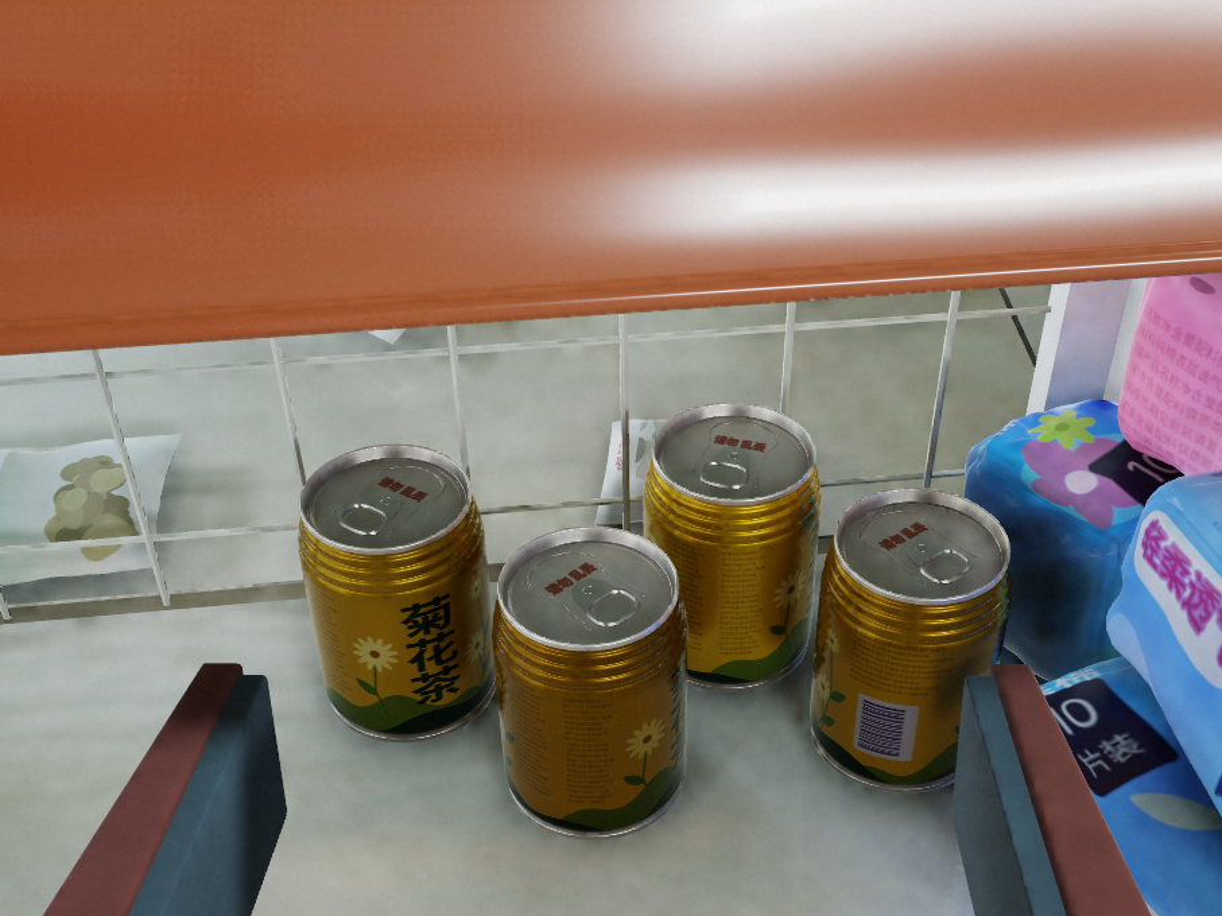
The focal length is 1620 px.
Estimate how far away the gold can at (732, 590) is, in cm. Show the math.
Actual size ≈ 10.7 cm
Opposite edges: (732, 403), (732, 692)
Size in the image = 692 - 403 = 289 px
Distance = focal length × actual size / size in the image = 1620 × 10.7 / 289 = 60.0 cm
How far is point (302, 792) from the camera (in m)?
0.569
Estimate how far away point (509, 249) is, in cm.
18.0
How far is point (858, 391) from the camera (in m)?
0.742
